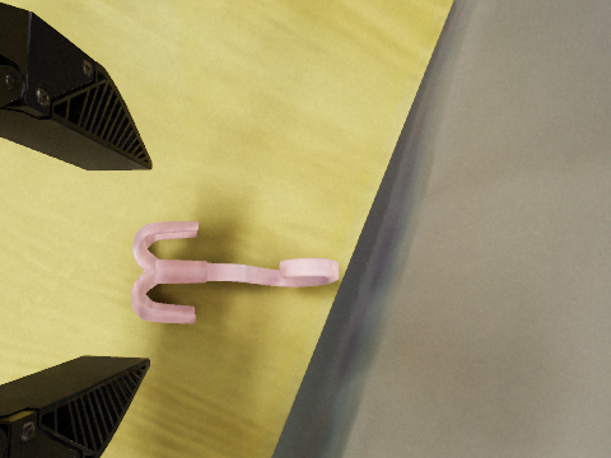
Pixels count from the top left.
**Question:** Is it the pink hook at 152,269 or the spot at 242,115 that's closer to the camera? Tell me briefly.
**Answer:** Looks like the pink hook at 152,269.

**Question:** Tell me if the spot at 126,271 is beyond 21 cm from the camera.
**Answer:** Yes

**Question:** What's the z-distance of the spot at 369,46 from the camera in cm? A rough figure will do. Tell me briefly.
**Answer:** 33 cm from the camera.

